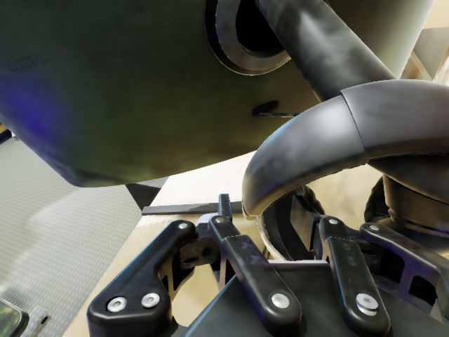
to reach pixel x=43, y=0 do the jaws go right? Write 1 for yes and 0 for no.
0
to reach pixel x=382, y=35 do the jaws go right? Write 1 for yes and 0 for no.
1
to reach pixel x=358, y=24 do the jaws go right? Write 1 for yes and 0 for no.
1
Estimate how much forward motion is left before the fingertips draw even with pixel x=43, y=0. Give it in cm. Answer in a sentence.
To be level with pixel x=43, y=0, the gripper must still advance 7.9 centimeters.
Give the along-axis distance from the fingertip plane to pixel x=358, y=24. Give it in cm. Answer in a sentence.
To be level with pixel x=358, y=24, the gripper must still advance 16.1 centimeters.
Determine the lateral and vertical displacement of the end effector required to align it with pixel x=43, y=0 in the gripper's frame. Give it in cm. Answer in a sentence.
In the gripper frame, pointing the fingers straight at pixel x=43, y=0 calls for a shift of 17.9 centimeters left and 15.7 centimeters up.
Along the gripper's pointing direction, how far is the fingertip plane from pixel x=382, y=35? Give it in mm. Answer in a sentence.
Along where the gripper points, the separation between its tips and pixel x=382, y=35 is 199 millimeters.
